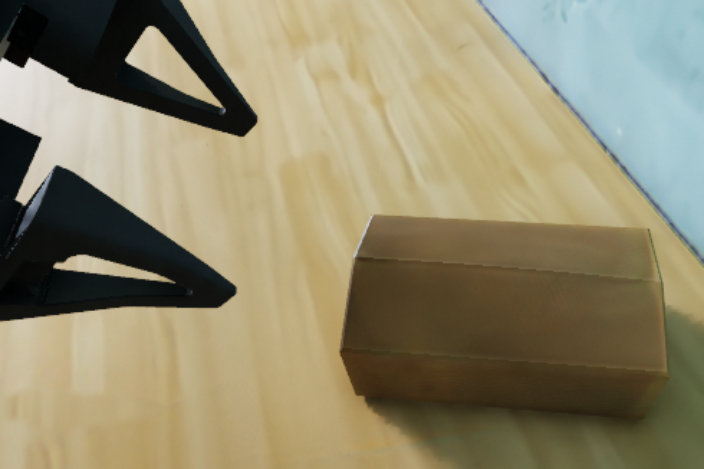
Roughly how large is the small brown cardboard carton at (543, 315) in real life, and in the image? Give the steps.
Actual size ≈ 14.8 cm
Edge pixels: (346, 299), (666, 326)
Size in the image = √((666 - 346)² + (326 - 299)²) = 321 px
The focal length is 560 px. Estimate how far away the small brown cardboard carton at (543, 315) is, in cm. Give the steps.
Distance = focal length · actual size / size in the image = 560 · 14.8 / 321 = 25.8 cm
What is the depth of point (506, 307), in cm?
25.9
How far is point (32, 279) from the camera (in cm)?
18.2
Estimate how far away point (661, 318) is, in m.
0.253
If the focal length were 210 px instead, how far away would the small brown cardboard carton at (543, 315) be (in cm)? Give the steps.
Distance = focal length · actual size / size in the image = 210 · 14.8 / 321 = 9.7 cm
